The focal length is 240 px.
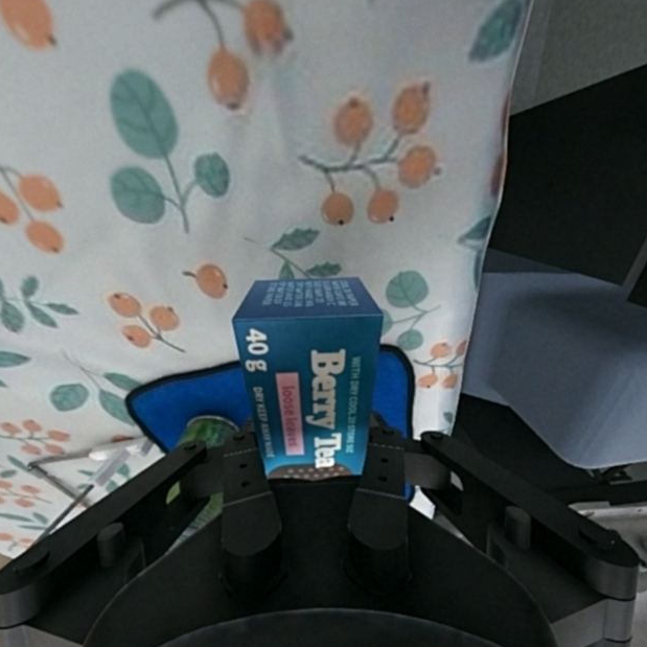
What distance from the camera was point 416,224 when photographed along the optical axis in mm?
171

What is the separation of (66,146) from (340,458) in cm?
22.6

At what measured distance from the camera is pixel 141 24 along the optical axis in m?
0.12

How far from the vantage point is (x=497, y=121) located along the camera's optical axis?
0.15 metres

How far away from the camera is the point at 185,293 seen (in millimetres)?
179

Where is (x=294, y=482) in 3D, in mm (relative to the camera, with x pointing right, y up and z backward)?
(-10, -52, -73)

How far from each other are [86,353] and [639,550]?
0.69 metres

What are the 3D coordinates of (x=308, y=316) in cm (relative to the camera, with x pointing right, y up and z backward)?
(-0.5, 0.2, -7.8)

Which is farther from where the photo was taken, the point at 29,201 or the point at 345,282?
the point at 29,201

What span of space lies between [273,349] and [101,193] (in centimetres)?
16.2

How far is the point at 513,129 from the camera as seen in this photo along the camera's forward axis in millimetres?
291

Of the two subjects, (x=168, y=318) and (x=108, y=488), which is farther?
(x=108, y=488)

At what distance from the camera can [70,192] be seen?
146 mm

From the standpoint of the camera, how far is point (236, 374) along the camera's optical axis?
209 millimetres

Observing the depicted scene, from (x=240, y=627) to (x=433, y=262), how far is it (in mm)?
197

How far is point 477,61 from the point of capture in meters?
0.14

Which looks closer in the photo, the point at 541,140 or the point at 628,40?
the point at 541,140

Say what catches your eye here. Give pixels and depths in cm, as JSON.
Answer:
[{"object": "wire rack", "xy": [113, 457], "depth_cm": 22.5}]
